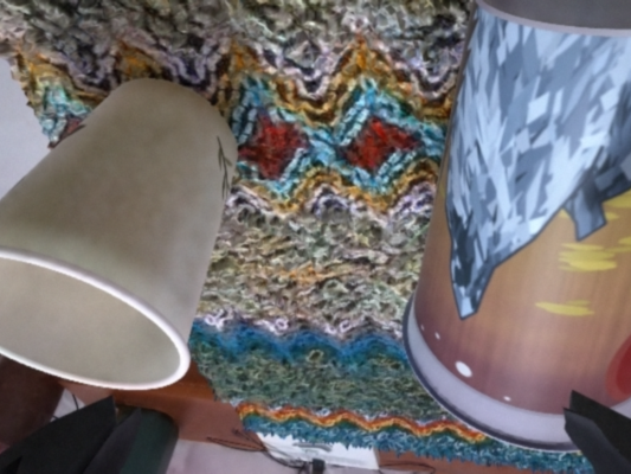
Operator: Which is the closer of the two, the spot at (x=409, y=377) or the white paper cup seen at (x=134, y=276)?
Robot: That would be the white paper cup seen at (x=134, y=276).
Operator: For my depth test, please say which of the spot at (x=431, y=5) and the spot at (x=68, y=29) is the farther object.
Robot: The spot at (x=68, y=29), it's more distant.
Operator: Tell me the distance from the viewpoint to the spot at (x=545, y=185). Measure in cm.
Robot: 10.1 cm from the camera.
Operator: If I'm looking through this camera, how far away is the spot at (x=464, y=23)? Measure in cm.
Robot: I'd say 13.8 cm.
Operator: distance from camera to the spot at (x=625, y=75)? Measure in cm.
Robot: Close to 8.4 cm.
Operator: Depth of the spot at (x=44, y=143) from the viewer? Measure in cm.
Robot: 122.4 cm.
